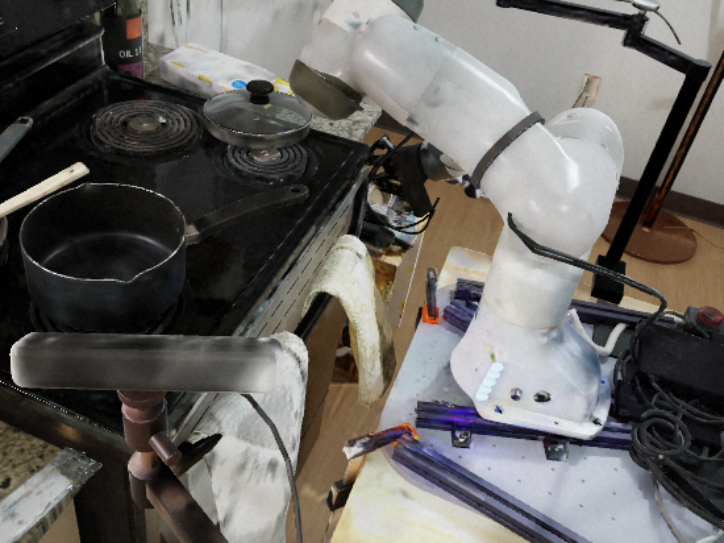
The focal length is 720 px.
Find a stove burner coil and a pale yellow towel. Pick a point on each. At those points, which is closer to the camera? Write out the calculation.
Stove burner coil: pixel (146, 128), depth ≈ 130.4 cm
Pale yellow towel: pixel (340, 276), depth ≈ 113.1 cm
Comparison: 113.1 < 130.4
Closer: pale yellow towel
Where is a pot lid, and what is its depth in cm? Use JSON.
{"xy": [249, 107], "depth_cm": 130.5}
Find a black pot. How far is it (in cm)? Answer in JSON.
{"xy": [120, 229], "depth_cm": 103.7}
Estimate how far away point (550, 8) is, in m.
1.20
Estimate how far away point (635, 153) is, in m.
2.91
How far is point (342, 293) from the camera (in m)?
1.11
